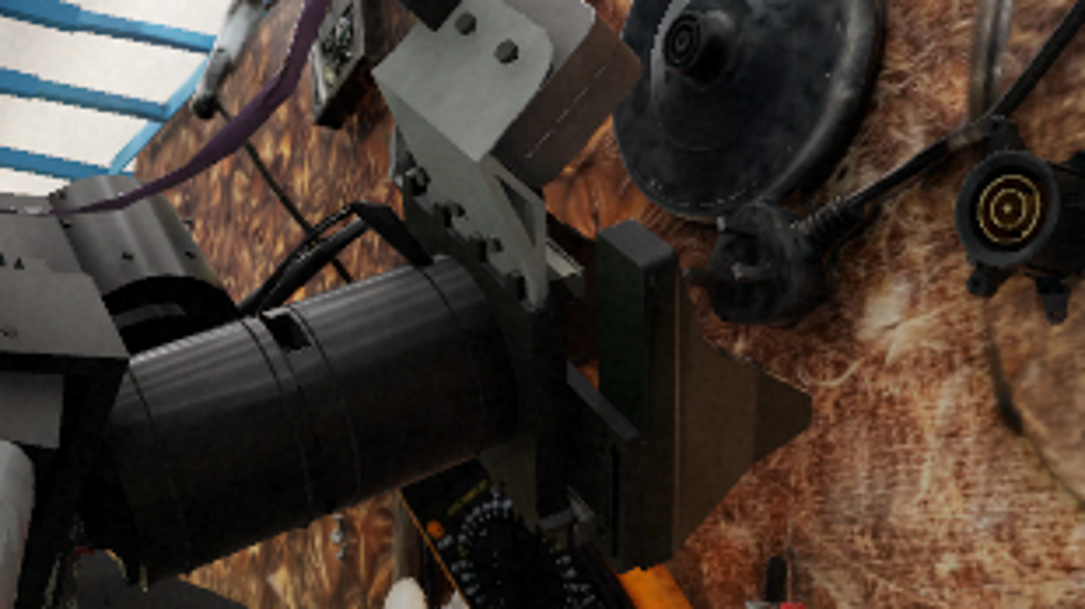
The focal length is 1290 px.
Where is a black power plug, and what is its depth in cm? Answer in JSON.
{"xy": [768, 260], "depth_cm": 49.0}
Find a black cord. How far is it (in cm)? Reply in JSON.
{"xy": [869, 194], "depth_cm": 46.3}
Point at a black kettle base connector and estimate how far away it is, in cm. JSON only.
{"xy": [1002, 197], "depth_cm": 40.4}
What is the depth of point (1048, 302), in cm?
40.5
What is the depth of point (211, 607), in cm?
57.2
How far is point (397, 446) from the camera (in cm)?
33.0
